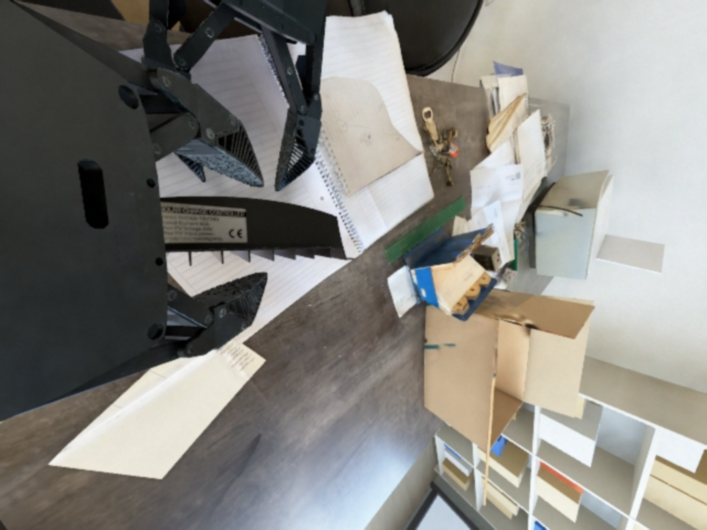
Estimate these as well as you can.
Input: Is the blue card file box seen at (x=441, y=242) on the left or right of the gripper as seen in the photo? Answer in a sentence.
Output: Relative to the end effector, the blue card file box seen at (x=441, y=242) falls on the right.
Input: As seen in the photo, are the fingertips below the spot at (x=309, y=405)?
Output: No.
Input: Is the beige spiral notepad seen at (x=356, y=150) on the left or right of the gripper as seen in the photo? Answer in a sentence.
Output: Relative to the end effector, the beige spiral notepad seen at (x=356, y=150) falls on the right.
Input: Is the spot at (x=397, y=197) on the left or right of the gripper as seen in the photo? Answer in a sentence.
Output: Relative to the end effector, the spot at (x=397, y=197) falls on the right.
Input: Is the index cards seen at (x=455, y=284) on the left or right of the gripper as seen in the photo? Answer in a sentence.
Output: Relative to the end effector, the index cards seen at (x=455, y=284) falls on the right.
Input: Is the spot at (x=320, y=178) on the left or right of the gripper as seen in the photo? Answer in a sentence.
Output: Relative to the end effector, the spot at (x=320, y=178) falls on the right.
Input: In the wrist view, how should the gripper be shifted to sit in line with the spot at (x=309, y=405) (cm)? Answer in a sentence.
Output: To center the spot at (x=309, y=405) on the tool axis, the gripper moves 0.1 cm right and 28.1 cm down.
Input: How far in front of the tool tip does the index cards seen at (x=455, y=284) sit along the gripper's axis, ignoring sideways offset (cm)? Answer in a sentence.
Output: The forward distance from the fingertips along the gripper's axis to the index cards seen at (x=455, y=284) is 25.4 cm.
